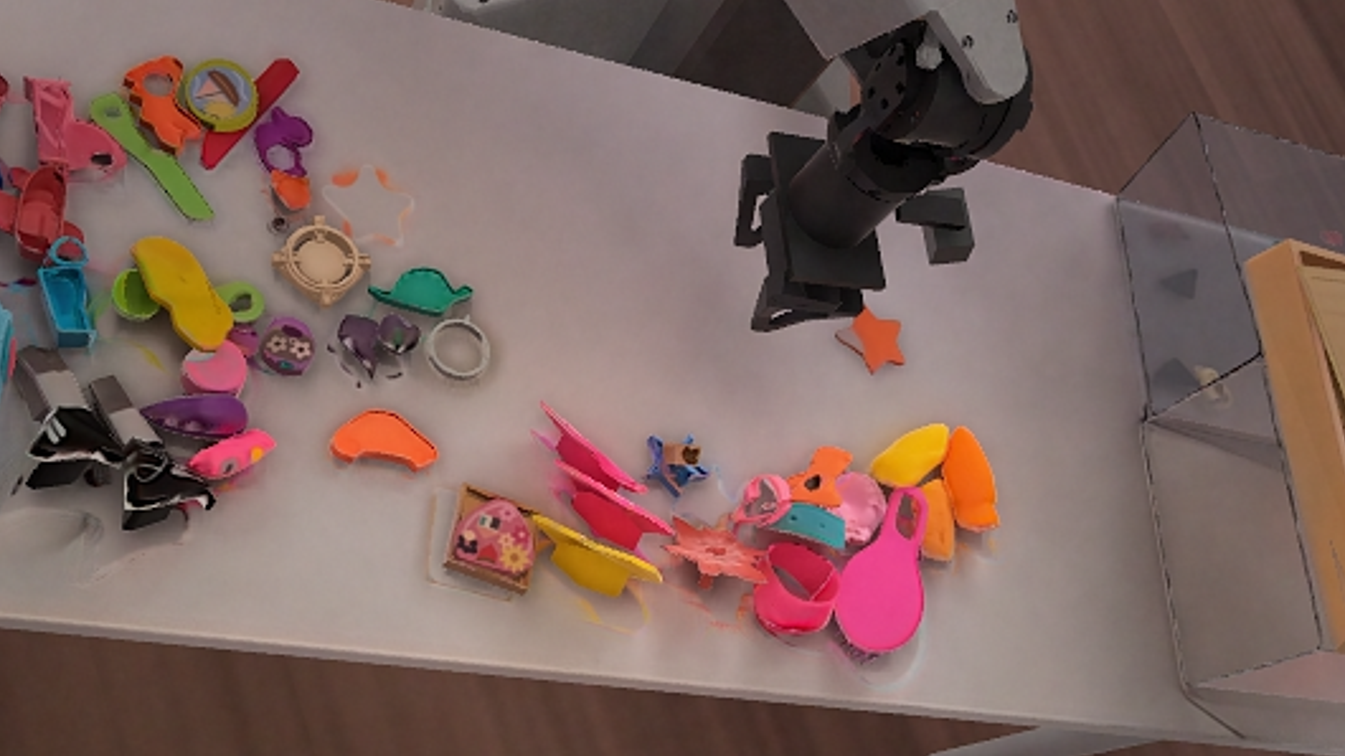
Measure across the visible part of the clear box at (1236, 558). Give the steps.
Actual size ≈ 23.7 cm
Opposite edges: (1183, 398), (1282, 694)
Size in the image = √((1282 − 1183)² + (694 − 398)²) = 312 px
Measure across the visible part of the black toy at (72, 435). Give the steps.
Actual size ≈ 6.9 cm
Opposite edges: (67, 365), (76, 479)
Size in the image = √((76 − 67)² + (479 − 365)²) = 114 px
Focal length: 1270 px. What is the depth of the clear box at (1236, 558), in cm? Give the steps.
Distance from the camera = focal length × actual size / size in the image = 1270 × 23.7 / 312 = 96.5 cm
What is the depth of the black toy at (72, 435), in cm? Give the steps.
Distance from the camera = focal length × actual size / size in the image = 1270 × 6.9 / 114 = 76.9 cm
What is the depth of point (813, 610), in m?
0.841
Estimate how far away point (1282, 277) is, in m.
0.936
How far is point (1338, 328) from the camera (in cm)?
91.3
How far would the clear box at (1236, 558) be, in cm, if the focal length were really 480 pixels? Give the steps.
Distance from the camera = focal length × actual size / size in the image = 480 × 23.7 / 312 = 36.5 cm
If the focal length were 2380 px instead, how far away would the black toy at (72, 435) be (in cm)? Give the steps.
Distance from the camera = focal length × actual size / size in the image = 2380 × 6.9 / 114 = 144.1 cm
